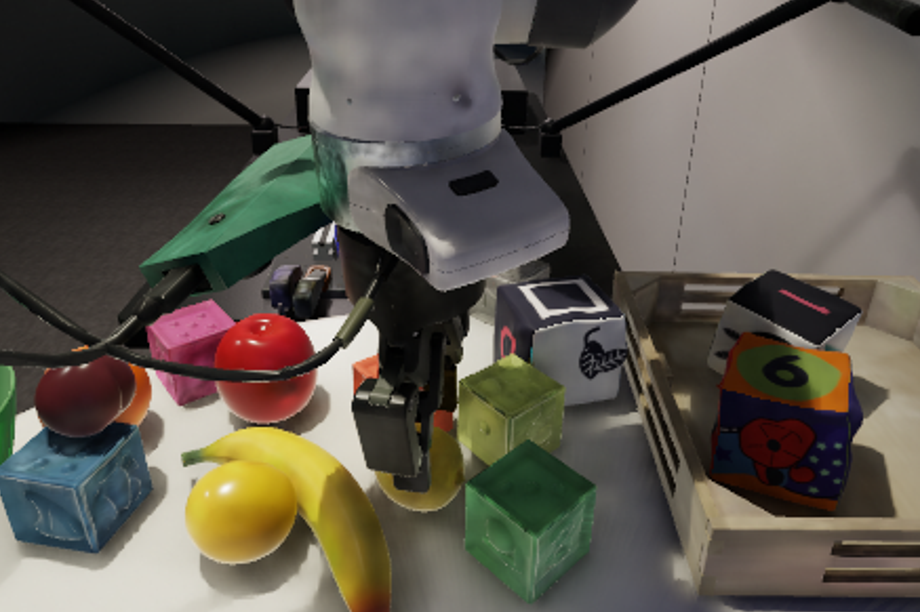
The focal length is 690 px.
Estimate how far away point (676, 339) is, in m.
0.625
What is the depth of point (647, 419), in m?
0.511
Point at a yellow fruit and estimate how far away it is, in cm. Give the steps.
Pixel: (243, 499)
Opposite edges: (185, 512), (296, 512)
Size in the image = 296 - 185 = 111 px
True size: about 5.9 cm
Depth = focal length * true size / size in the image = 690 * 5.9 / 111 = 36.7 cm
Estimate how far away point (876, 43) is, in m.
1.211
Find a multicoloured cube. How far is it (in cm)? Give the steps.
Pixel: (801, 413)
Opposite edges: (770, 495), (804, 349)
Size in the image = sqrt((804 - 770)^2 + (495 - 349)^2) = 150 px
True size: about 9.9 cm
Depth = focal length * true size / size in the image = 690 * 9.9 / 150 = 45.5 cm
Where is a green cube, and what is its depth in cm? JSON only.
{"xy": [527, 528], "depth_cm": 36.4}
